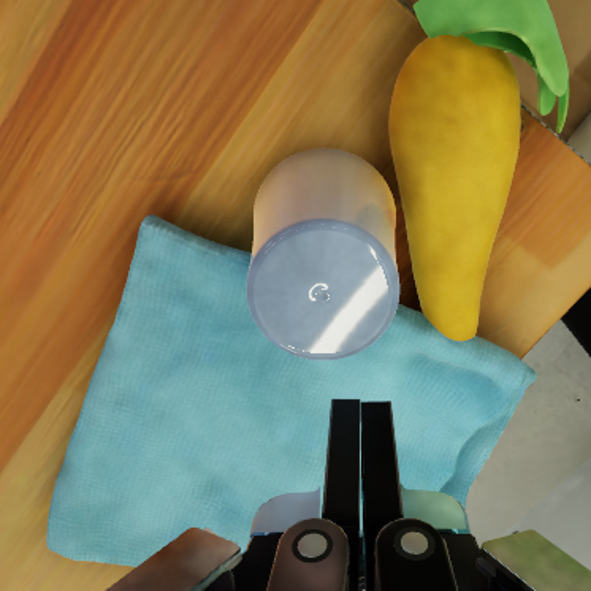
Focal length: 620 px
The width across the translucent cup works out to 36 millimetres.
Seen from the camera, the yellow squash lies at a depth of 176 millimetres.
